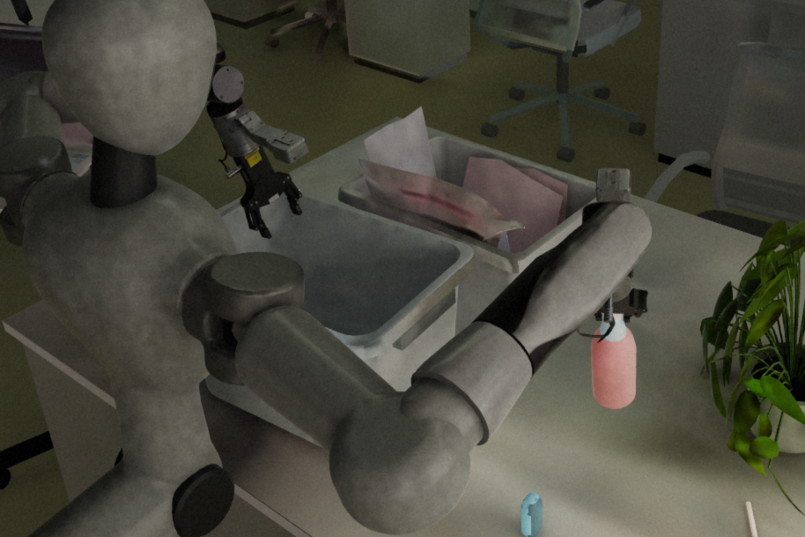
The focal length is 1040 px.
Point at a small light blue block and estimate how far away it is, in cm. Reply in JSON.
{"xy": [536, 512], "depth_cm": 142.8}
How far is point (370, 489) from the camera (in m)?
0.90
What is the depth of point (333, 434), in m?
0.97
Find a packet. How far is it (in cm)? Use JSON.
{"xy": [474, 214], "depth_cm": 167.2}
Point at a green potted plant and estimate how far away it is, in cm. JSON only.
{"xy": [792, 375], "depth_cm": 156.9}
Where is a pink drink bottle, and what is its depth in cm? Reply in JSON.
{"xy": [615, 388], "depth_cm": 143.7}
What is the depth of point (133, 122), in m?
1.17
